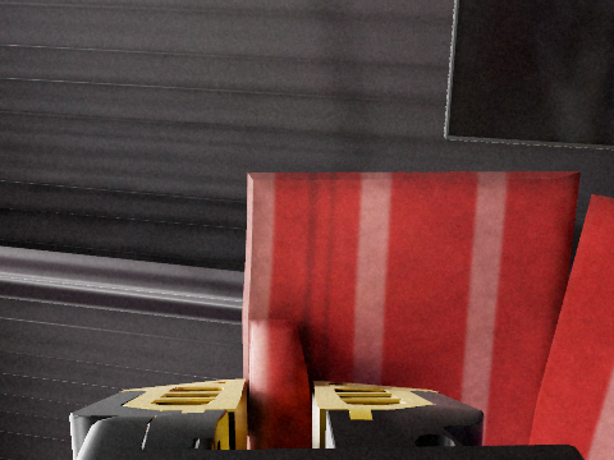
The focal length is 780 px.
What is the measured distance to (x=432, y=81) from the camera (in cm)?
194.6

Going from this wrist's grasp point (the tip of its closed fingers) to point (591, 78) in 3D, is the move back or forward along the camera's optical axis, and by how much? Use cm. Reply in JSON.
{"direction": "forward", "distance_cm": 121.0}

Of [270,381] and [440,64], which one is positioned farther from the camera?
[440,64]

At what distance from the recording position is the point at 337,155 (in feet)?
6.863

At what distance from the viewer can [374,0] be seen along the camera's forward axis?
1833mm

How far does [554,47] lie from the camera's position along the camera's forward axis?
1.397 meters

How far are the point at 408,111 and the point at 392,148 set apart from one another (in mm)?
108

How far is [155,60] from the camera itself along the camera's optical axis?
6.819 ft

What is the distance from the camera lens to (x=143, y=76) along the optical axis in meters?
2.089

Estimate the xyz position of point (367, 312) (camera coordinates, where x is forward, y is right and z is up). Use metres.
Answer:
(0.184, 0.014, -0.019)

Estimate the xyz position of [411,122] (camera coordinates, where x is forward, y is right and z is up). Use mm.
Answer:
(2022, 268, 278)

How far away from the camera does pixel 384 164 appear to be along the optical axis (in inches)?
81.51

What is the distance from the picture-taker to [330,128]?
206.3cm

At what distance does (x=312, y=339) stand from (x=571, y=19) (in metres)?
1.335

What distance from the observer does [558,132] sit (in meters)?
1.442

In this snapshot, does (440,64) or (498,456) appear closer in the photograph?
(498,456)

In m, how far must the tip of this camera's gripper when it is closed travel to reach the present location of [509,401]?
0.056

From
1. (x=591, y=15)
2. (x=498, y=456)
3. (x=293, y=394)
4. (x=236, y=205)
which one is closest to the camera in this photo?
(x=498, y=456)

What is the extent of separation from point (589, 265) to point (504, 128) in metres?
1.329

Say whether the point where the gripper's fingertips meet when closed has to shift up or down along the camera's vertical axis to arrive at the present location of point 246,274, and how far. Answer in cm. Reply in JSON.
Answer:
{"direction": "up", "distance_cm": 3.4}

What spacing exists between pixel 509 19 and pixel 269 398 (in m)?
1.344

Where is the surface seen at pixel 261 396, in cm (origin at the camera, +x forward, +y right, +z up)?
(17.2, -1.0, -3.7)

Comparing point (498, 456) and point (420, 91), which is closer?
point (498, 456)

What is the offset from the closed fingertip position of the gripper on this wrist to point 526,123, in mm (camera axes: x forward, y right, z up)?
(1258, 409, 240)

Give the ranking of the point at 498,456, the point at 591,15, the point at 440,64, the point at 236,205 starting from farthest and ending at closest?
1. the point at 236,205
2. the point at 440,64
3. the point at 591,15
4. the point at 498,456

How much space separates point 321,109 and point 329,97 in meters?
0.041

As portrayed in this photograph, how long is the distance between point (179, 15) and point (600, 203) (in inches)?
75.92
